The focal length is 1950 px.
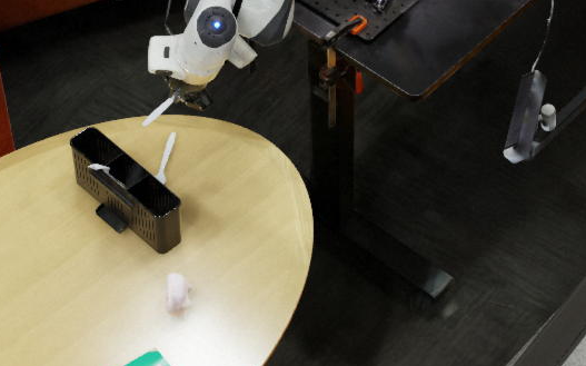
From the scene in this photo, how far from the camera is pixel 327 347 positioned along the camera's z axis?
4.134m

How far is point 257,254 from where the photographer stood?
3.608m

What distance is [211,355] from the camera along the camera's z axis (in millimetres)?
3470

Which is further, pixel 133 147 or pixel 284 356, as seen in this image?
pixel 284 356

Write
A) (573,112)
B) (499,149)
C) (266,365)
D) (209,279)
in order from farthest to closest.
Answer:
(499,149) > (266,365) > (209,279) > (573,112)

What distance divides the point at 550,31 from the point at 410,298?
89.5 centimetres

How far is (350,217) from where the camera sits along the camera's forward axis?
167.52 inches

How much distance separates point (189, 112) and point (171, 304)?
1151 millimetres

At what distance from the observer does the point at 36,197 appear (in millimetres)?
3703

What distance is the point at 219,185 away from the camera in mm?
3712

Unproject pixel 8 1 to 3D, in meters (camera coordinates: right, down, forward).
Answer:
(-0.646, -0.411, 4.429)

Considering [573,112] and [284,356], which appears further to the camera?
[284,356]

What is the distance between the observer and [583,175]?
4421mm

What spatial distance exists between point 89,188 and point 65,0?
0.932 meters

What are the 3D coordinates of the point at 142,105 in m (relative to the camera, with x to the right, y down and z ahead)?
(-0.352, -0.182, 4.576)

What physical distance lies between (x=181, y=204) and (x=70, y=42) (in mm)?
1137

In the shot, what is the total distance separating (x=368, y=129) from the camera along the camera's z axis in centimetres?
451.7
